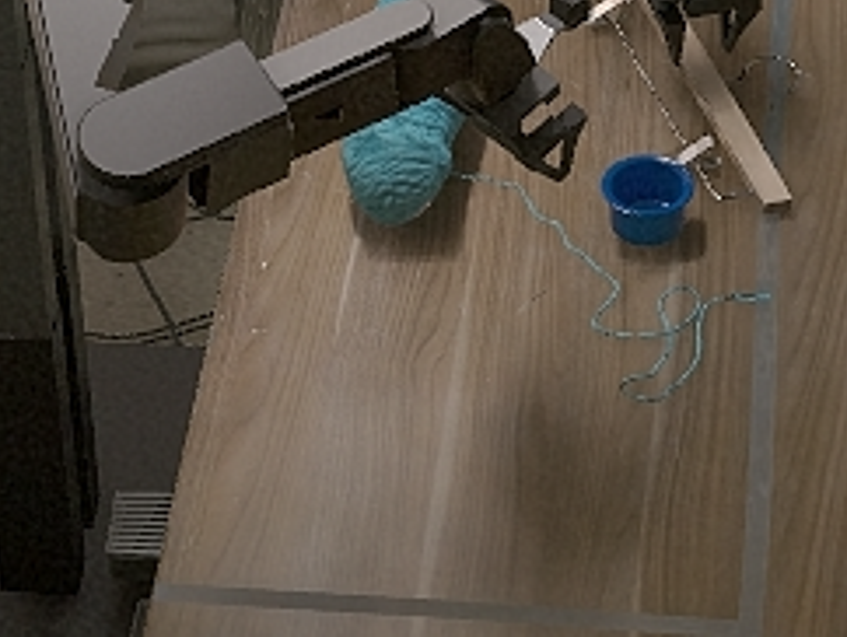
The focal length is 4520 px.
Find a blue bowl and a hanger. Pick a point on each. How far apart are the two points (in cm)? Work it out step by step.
Blue bowl: pixel (652, 218), depth ≈ 395.5 cm
Hanger: pixel (715, 103), depth ≈ 410.1 cm
Gap across the image ≈ 12.4 cm
Depth gap = 410.1 - 395.5 = 14.6 cm
Distance = √(gap across the image² + depth gap²) = √(12.4² + 14.6²) = 19.2 cm
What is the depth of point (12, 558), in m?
4.53
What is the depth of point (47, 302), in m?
4.31
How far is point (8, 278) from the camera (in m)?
4.29
